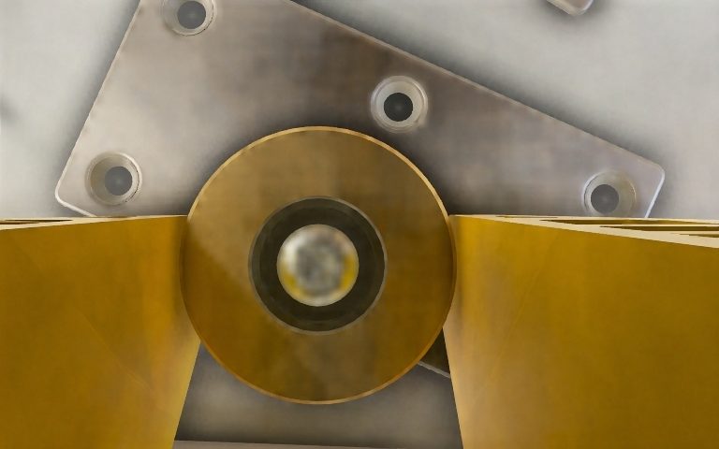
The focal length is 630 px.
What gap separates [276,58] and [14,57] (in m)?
0.04

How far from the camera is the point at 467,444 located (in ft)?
0.22

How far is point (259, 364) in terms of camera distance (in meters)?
0.07

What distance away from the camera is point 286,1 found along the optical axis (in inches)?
3.23

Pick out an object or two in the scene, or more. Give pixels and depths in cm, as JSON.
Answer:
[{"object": "silver metal plate", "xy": [198, 120], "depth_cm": 8.2}]

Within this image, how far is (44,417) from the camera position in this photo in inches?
1.70

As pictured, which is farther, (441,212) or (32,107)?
(32,107)

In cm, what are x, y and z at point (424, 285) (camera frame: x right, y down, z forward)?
(0.7, 0.7, 7.0)

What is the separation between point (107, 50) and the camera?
3.56 inches

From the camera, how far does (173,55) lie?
0.08m

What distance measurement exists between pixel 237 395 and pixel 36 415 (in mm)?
51

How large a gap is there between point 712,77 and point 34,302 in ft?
0.30

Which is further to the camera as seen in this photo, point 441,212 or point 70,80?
point 70,80

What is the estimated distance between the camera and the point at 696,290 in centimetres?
2.4

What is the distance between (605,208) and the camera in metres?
0.09

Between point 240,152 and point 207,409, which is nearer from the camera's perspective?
point 240,152

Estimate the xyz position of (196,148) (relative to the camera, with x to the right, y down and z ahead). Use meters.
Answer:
(-0.021, -0.010, 0.082)

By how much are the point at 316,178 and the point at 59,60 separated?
0.156 feet
